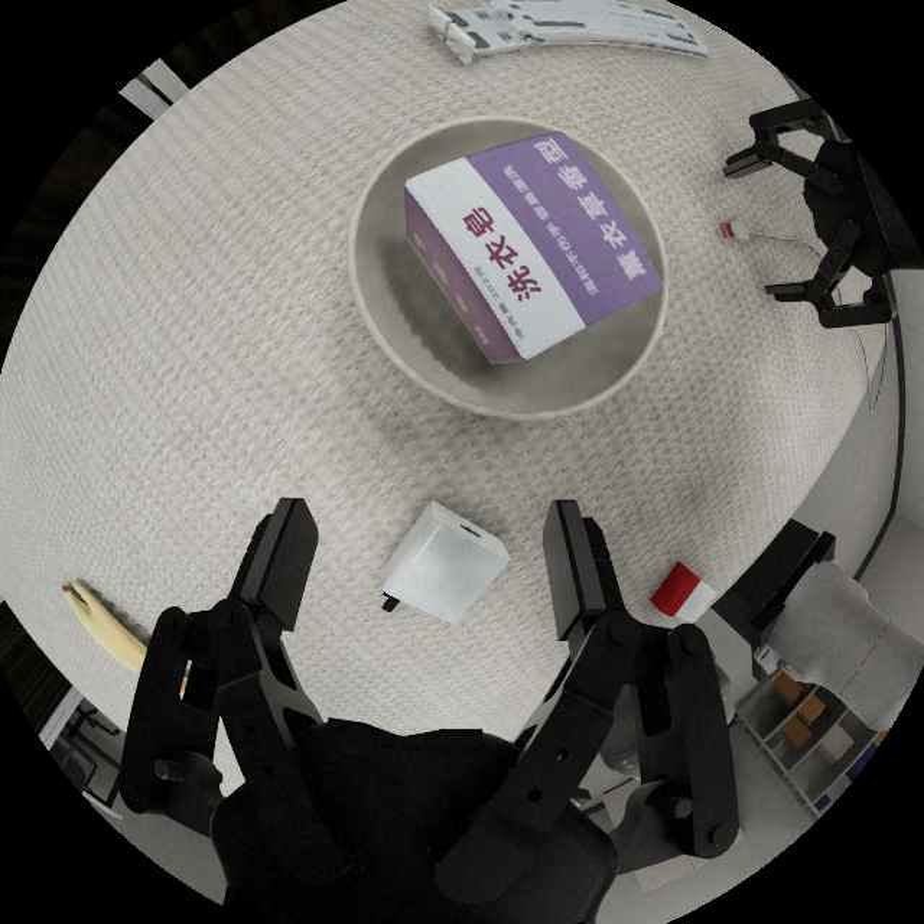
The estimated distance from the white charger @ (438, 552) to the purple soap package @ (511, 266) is thirteen centimetres.
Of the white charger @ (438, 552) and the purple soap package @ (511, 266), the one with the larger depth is the white charger.
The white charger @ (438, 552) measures five centimetres across.
